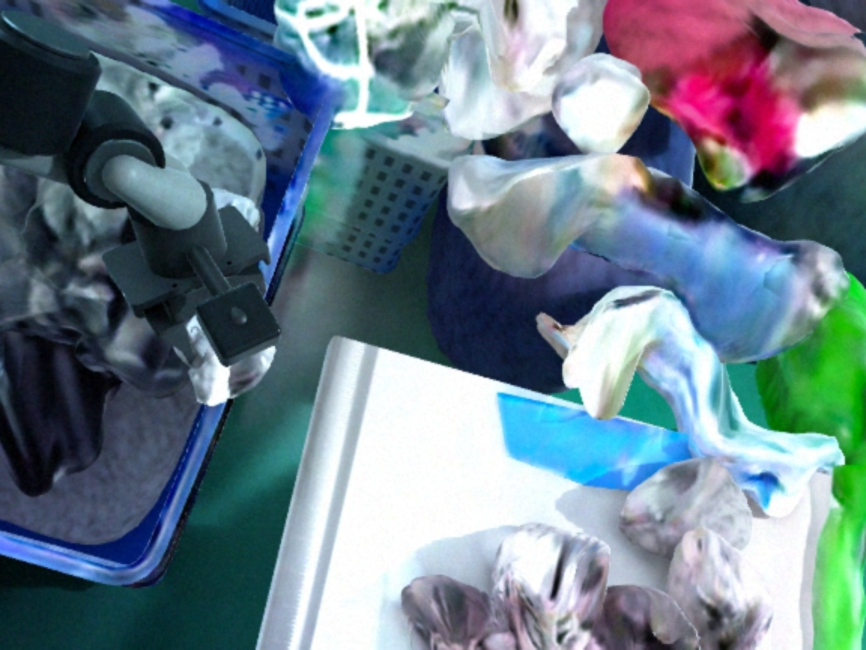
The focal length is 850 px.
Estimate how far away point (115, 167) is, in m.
0.489
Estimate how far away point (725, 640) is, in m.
0.669
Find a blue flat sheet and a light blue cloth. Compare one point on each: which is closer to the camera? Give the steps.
Blue flat sheet: pixel (549, 434), depth ≈ 75.9 cm
Light blue cloth: pixel (648, 333), depth ≈ 86.0 cm
Comparison: 75.9 < 86.0
Closer: blue flat sheet
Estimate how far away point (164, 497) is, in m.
1.062
